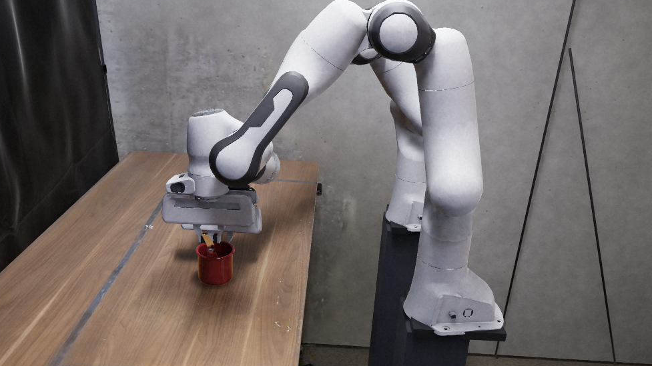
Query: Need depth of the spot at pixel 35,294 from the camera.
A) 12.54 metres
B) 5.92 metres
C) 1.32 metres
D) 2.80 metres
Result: C
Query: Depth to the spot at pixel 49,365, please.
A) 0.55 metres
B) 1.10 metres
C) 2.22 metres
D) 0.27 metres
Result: B
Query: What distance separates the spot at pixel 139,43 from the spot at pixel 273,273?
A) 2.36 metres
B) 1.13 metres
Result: B
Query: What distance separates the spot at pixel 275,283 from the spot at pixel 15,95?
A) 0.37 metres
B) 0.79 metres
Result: B
